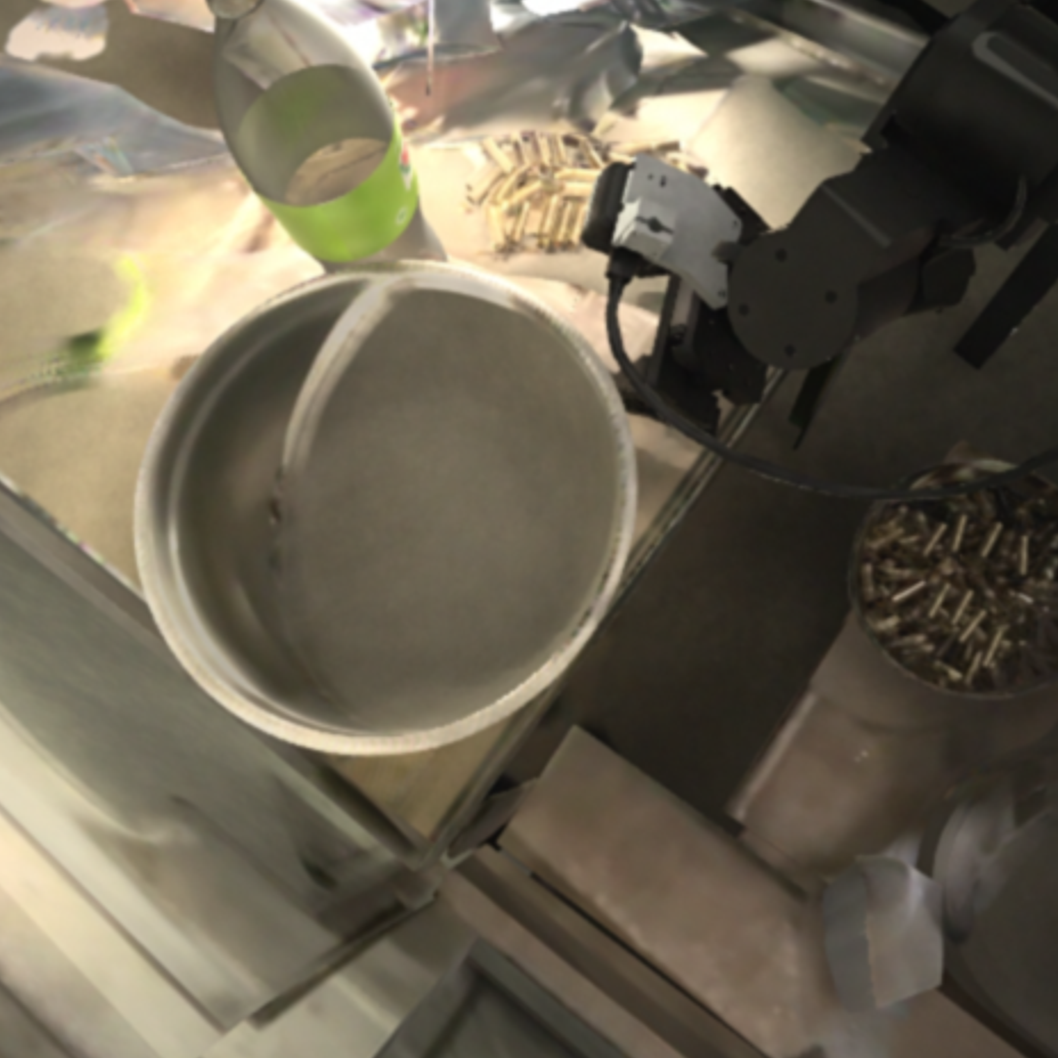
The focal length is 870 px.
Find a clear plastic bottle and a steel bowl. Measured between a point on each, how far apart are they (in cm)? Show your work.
Clear plastic bottle: pixel (313, 158), depth ≈ 39.7 cm
Steel bowl: pixel (450, 518), depth ≈ 54.9 cm
Offset across the image ≈ 17.2 cm
Depth offset = 54.9 − 39.7 = 15.2 cm
Distance = √(offset across the image² + depth offset²) = √(17.2² + 15.2²) = 23.0 cm
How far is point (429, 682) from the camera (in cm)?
51.7
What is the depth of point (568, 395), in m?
0.490
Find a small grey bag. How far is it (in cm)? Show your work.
Position in the image: (869, 929)
Opposite edges: (825, 933), (941, 933)
Size in the image = 941 − 825 = 116 px
Real size ≈ 8.1 cm
Distance from the camera = focal length × real size ÷ size in the image = 870 × 8.1 ÷ 116 = 60.8 cm
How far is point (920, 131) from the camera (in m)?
0.365
